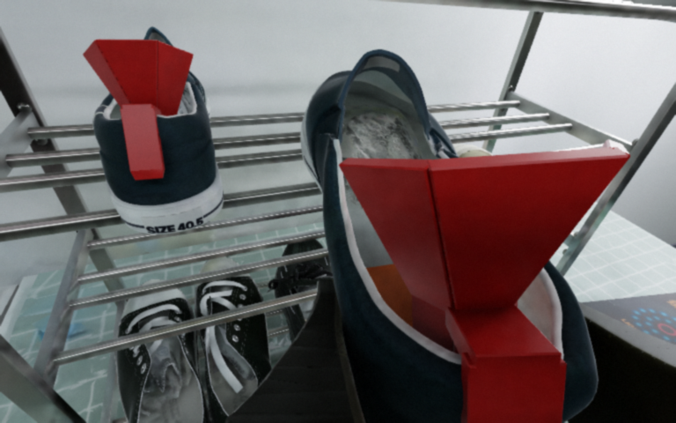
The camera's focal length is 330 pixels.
**Break down the path from the hand to the metal shoe rack at x=40, y=393 into its three gripper-frame parts.**
Left 10 inches, then down 6 inches, then forward 4 inches.

